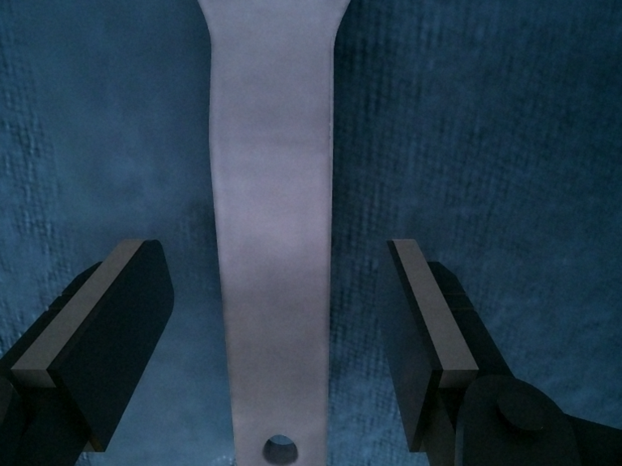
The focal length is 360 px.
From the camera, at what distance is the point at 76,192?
0.103 meters

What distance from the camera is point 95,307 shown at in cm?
6.1

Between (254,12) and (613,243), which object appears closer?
(254,12)

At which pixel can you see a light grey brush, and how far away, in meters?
(256, 248), 0.066 meters

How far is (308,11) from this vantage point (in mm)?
60

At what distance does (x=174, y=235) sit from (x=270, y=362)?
0.053m

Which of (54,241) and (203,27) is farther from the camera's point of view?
(54,241)

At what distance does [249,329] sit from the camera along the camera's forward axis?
0.239ft

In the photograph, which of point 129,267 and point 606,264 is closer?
point 129,267

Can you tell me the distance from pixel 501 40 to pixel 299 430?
106mm

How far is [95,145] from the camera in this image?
9.8cm

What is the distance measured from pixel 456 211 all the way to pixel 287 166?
0.064 metres

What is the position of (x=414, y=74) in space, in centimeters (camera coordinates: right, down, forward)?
(2.6, -4.0, 9.1)

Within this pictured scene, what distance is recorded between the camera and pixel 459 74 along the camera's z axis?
9.0cm

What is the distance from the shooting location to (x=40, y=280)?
113 millimetres

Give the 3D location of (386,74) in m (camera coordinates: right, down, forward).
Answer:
(0.019, -0.041, 0.091)

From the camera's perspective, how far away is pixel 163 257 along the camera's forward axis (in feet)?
0.277

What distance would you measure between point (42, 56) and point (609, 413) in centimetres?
21.4
